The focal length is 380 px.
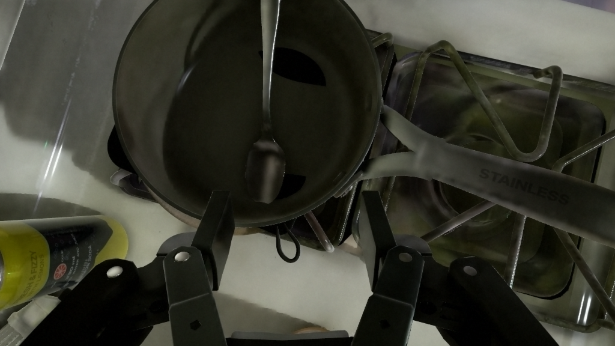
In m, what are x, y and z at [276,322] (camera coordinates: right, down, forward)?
(-0.029, 0.139, 0.351)

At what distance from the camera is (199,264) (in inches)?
4.53

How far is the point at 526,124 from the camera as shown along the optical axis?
1.248ft

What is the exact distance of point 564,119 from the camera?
378 millimetres

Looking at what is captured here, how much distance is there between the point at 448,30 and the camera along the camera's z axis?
1.210 feet

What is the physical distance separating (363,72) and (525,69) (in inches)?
7.58

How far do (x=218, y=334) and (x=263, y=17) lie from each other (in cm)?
20.9

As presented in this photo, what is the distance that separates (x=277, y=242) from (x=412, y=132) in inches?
5.36

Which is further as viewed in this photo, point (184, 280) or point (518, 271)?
point (518, 271)

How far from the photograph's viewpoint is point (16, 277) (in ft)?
0.73

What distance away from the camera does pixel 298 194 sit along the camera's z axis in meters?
0.30

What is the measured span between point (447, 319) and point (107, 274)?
0.10 m

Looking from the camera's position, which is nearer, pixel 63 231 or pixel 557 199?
pixel 557 199

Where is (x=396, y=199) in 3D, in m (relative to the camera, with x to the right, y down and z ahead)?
(0.089, 0.027, 0.376)

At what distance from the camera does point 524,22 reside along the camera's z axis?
0.36 meters

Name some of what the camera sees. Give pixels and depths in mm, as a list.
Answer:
- grate (450, 50): 327 mm
- utensil (265, 165): 301 mm

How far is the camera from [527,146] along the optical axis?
14.91 inches

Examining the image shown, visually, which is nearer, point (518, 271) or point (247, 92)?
point (247, 92)
